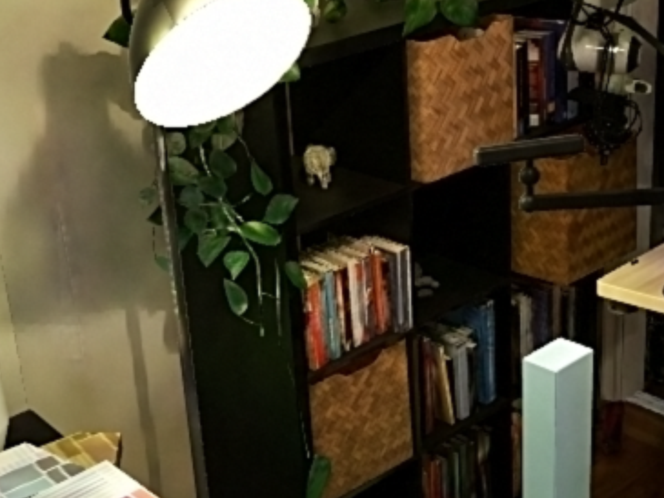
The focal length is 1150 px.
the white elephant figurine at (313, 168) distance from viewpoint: 2.60 m
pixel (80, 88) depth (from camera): 2.42 m
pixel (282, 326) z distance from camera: 2.48 m
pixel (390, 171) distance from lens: 2.63 m
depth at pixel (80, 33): 2.39 m
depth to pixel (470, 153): 2.68 m
